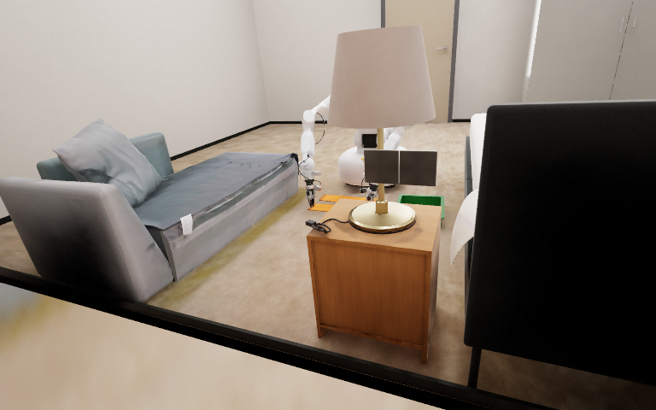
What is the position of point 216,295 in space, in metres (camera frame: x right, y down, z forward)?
(-0.526, 0.429, 1.612)

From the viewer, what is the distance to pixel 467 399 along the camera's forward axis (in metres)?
1.029

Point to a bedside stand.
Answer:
(387, 282)

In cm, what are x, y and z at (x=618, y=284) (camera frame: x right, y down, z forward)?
(64.5, 17.7, 75.7)

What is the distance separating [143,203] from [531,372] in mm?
1969

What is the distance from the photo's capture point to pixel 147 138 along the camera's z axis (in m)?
2.309

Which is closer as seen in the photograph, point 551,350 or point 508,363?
point 551,350

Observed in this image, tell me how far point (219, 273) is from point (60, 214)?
0.750m

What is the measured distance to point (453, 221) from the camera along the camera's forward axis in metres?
2.117

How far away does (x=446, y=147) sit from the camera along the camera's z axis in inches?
146.73

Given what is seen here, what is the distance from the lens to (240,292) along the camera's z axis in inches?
63.85

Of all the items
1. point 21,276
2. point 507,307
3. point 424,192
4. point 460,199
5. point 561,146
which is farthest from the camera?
point 424,192

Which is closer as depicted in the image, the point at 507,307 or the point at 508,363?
the point at 507,307

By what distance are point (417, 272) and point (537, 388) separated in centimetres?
52.0

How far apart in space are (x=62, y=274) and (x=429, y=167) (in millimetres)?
1903

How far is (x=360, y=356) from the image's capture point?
122.1 centimetres

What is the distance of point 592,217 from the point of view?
724mm

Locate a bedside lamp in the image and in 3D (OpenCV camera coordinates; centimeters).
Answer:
(383, 79), at (14.5, -33.2, 90.0)

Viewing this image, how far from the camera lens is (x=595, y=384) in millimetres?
1053

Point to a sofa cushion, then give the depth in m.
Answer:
[87, 159], 1.670 m
